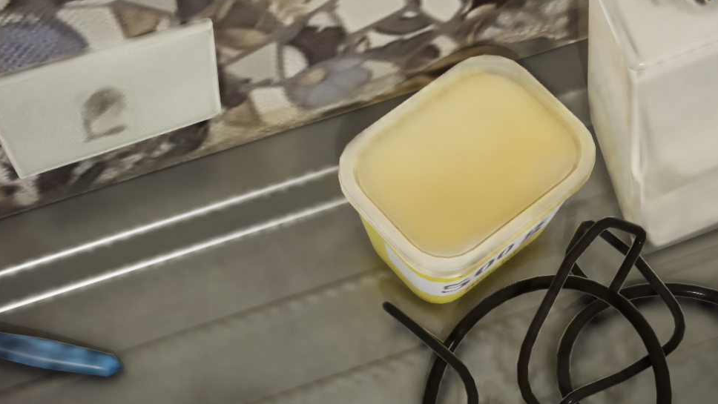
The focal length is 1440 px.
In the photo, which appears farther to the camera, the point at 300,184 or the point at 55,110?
the point at 300,184

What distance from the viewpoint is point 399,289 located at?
78.2 centimetres

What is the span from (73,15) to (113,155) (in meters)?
0.127

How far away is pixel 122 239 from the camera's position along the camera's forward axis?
77.6cm

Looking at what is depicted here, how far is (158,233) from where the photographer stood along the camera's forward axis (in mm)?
781

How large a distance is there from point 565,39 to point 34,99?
12.29 inches

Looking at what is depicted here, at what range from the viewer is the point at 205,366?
76.1 cm

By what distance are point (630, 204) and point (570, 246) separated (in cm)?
3.9

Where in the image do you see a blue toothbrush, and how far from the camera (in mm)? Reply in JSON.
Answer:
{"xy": [69, 353], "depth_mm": 752}

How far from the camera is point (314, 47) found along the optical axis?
2.451ft

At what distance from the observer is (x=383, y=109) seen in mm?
812

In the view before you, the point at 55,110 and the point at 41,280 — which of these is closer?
the point at 55,110

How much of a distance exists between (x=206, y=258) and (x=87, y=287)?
66 mm

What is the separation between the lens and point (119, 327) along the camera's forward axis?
77.2 cm

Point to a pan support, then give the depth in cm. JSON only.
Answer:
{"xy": [587, 285], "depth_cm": 71.0}

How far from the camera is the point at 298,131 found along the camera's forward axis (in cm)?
80.6

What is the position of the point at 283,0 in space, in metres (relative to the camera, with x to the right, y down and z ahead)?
(-0.037, -0.099, 0.703)

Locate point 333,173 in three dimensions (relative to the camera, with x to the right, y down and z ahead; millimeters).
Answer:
(-14, -16, 795)
